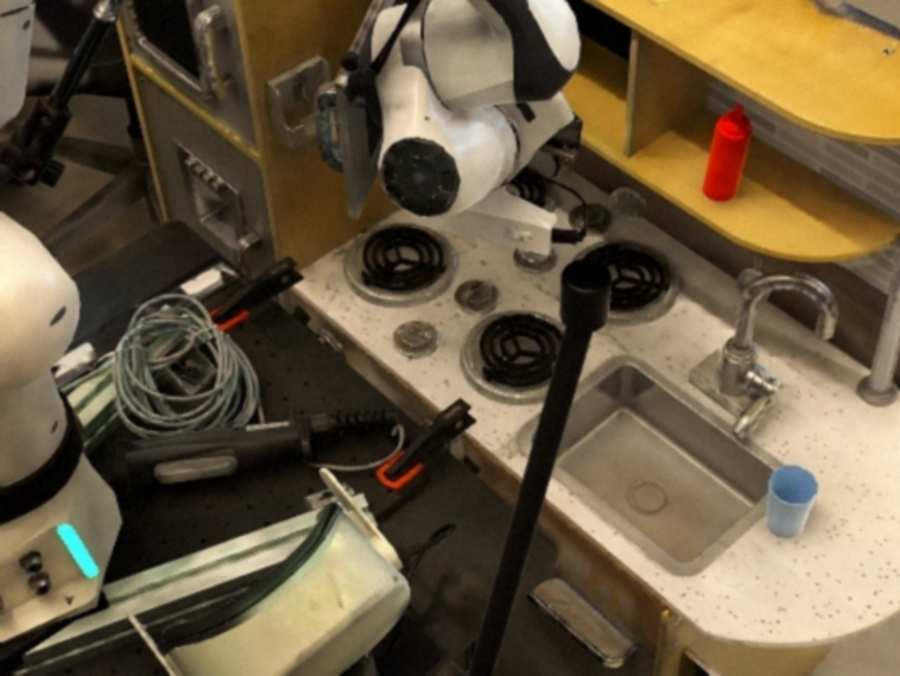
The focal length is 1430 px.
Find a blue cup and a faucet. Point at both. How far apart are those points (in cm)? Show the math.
Blue cup: pixel (797, 485), depth ≈ 144.1 cm
Faucet: pixel (747, 328), depth ≈ 149.1 cm
Offset across the image ≈ 16.2 cm
Depth offset = 149.1 - 144.1 = 5.0 cm
Distance = sqrt(offset across the image^2 + depth offset^2) = sqrt(16.2^2 + 5.0^2) = 17.0 cm
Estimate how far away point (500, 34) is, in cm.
112.0
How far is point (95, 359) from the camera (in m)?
1.412
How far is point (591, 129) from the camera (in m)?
1.509
